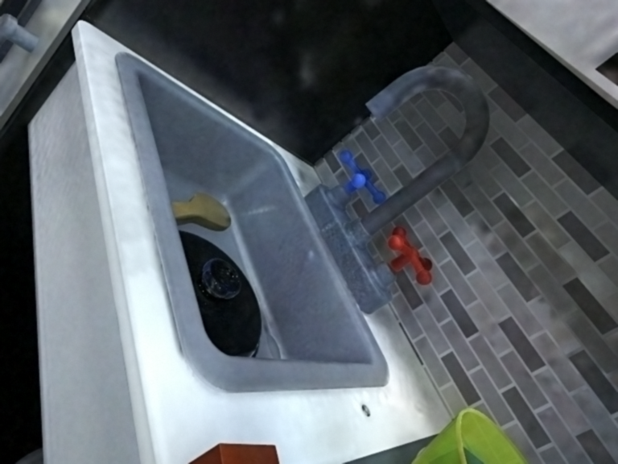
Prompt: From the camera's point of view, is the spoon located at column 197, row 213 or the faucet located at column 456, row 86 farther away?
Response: spoon

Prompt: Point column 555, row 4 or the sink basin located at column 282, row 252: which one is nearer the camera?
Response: point column 555, row 4

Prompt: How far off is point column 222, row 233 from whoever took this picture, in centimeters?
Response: 40.7

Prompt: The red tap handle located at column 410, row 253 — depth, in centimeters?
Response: 34.4

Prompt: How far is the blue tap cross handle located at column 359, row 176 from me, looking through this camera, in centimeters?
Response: 36.8

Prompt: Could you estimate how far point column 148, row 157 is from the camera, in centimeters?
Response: 24.4

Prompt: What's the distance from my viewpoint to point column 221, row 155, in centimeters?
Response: 39.9

